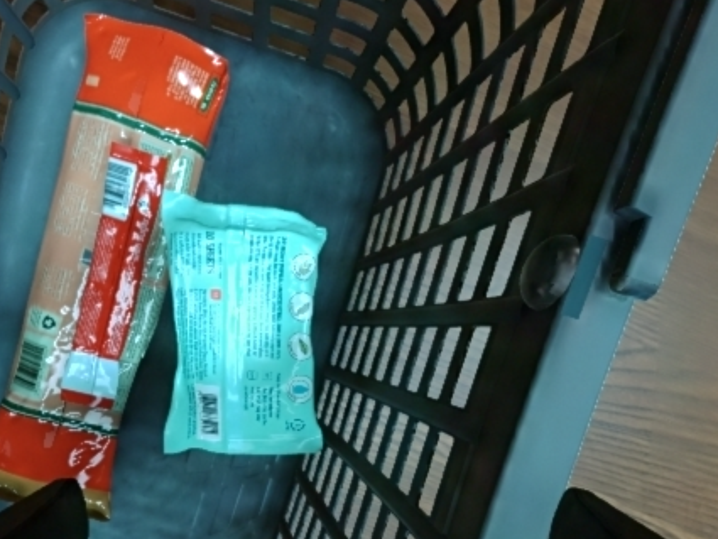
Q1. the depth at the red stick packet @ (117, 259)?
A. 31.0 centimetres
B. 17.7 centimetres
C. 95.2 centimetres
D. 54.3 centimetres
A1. A

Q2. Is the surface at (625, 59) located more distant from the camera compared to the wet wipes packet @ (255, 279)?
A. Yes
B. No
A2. B

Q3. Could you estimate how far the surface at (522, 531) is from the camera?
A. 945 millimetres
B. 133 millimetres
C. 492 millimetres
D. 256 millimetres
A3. B

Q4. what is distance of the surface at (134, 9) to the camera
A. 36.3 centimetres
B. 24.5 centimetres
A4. A

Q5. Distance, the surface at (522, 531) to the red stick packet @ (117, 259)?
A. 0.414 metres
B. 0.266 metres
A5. B

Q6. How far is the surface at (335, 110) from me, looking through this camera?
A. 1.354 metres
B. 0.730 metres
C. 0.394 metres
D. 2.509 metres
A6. C

